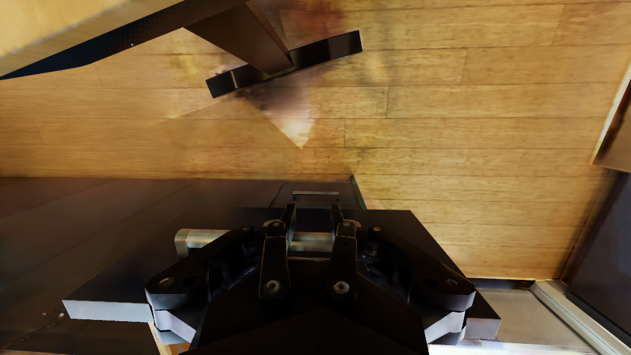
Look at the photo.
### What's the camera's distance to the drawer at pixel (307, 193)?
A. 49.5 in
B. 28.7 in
B. 28.7 in

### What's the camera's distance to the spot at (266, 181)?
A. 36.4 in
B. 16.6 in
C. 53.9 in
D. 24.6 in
A. 36.4 in

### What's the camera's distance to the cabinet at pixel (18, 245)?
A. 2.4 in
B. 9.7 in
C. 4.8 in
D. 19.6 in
D. 19.6 in

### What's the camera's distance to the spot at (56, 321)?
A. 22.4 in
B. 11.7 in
B. 11.7 in

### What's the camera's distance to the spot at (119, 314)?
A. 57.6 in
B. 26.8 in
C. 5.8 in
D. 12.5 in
C. 5.8 in

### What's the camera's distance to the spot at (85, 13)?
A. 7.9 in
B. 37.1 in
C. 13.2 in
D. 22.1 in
A. 7.9 in

